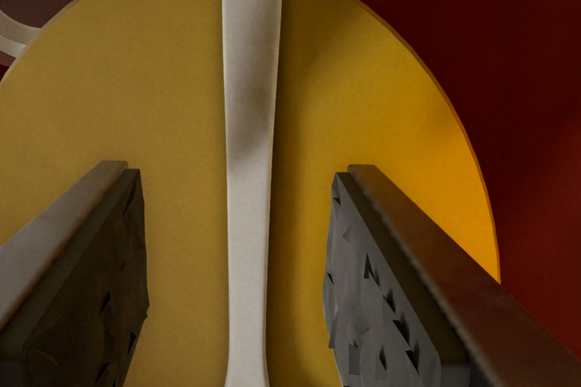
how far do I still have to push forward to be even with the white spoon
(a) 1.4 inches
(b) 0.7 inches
b
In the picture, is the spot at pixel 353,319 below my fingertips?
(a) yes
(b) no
a
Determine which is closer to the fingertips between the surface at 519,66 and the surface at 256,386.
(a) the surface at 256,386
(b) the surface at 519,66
a
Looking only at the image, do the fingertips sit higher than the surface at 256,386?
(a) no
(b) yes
b
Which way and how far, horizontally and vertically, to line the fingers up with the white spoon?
0.1 inches right, 0.3 inches down
